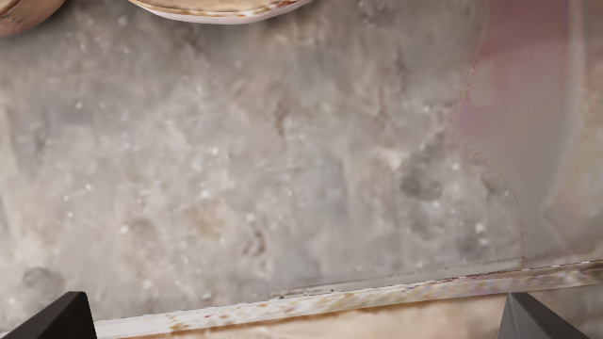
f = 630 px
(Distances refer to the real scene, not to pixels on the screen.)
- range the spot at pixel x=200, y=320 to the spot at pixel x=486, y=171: 9 cm
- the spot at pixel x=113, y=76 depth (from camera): 17 cm
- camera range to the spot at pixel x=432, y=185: 18 cm
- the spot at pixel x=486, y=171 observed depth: 18 cm
